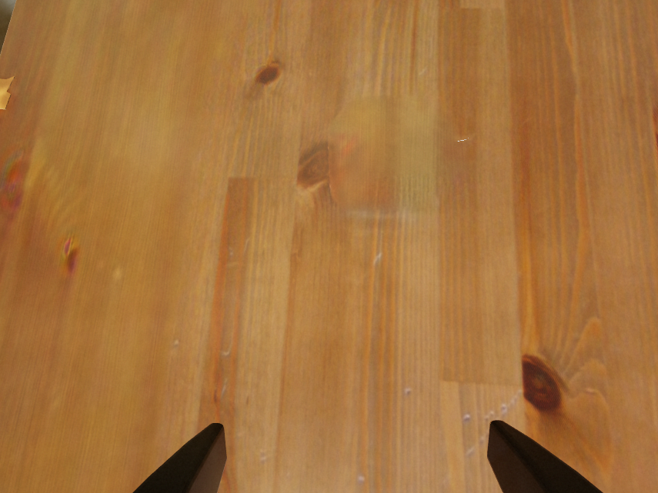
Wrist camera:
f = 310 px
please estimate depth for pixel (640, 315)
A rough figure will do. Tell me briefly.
That's 18 cm.

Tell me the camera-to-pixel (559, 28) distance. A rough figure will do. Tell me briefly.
21 cm or so.

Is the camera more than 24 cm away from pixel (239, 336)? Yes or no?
no

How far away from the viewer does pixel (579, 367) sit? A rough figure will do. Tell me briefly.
Maybe 18 cm.

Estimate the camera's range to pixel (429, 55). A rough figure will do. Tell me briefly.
21 cm or so.

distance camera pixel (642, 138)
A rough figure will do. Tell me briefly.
The camera is 20 cm from pixel (642, 138).

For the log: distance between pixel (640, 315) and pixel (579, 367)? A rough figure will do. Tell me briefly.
It's about 5 cm.

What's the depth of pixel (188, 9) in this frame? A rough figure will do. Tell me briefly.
Pixel (188, 9) sits about 23 cm away.

